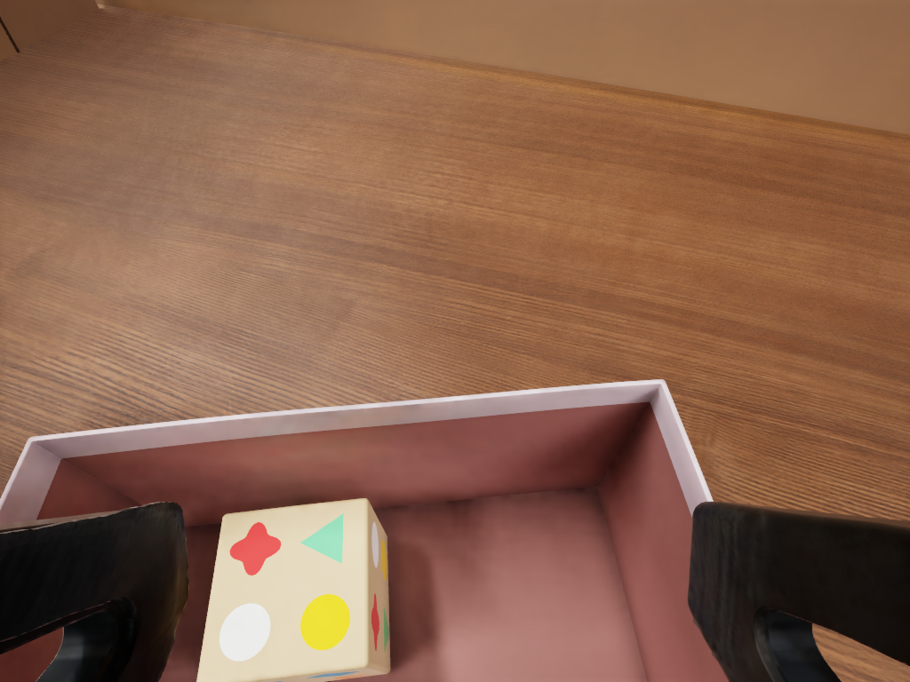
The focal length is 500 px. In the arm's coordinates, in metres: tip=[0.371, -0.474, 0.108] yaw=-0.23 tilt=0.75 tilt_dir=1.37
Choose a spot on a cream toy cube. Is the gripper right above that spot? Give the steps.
Cream toy cube: at (314, 617)
Going straight down, the gripper lands at: (462, 645)
Offset right in the image: about -0.045 m
Offset up in the image: about 0.004 m
Image right, in the arm's axes = (cos(yaw), sin(yaw)) = (cos(-0.23), sin(-0.23)) = (0.974, -0.228)
Image up, in the arm's axes = (-sin(yaw), cos(yaw)) = (0.228, 0.974)
Move = offset right * image right + offset up * image up = -0.045 * (0.974, -0.228) + 0.004 * (0.228, 0.974) = (-0.043, 0.014) m
Target = tip + move = (0.371, -0.474) + (-0.043, 0.014) = (0.328, -0.460) m
Distance to move = sqrt((-0.043)^2 + 0.014^2) = 0.045 m
Lined up (within 0.02 m)? 0.045 >= 0.02, so no
